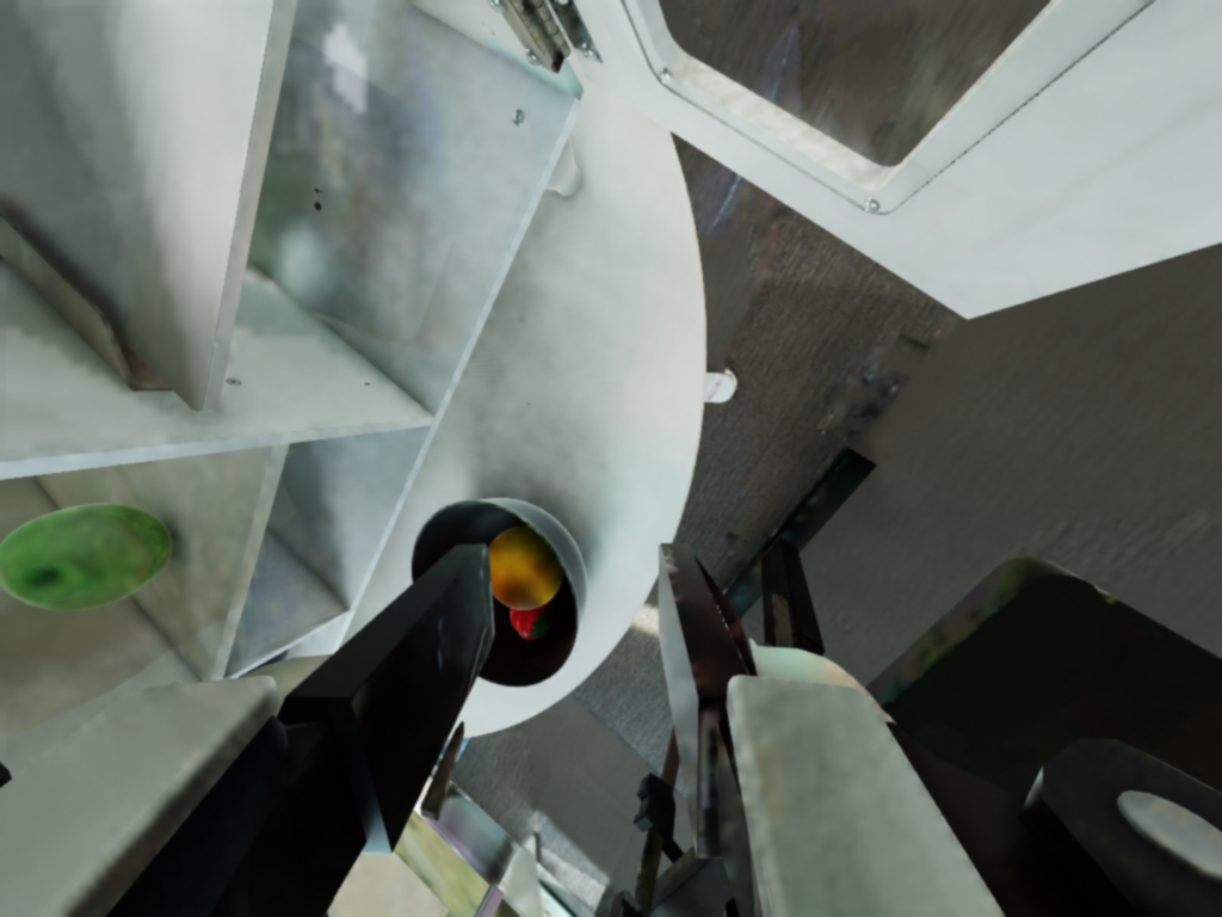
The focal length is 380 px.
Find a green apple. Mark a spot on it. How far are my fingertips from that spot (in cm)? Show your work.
Where the fingertips would meet: at (571, 588), depth ≈ 7.7 cm
Green apple: at (76, 565), depth ≈ 22.0 cm
Forward = object depth - fingertip depth = 22.0 - 7.7 = 14.3 cm
Right of the fingertips ≈ -30.3 cm
Down from the fingertips ≈ 3.6 cm
Distance = √(forward² + right² + down²) = √(14.3² + (-30.3)² + 3.6²) = 33.7 cm
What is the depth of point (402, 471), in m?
0.333
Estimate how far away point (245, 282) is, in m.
0.318
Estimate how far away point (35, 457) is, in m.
0.137
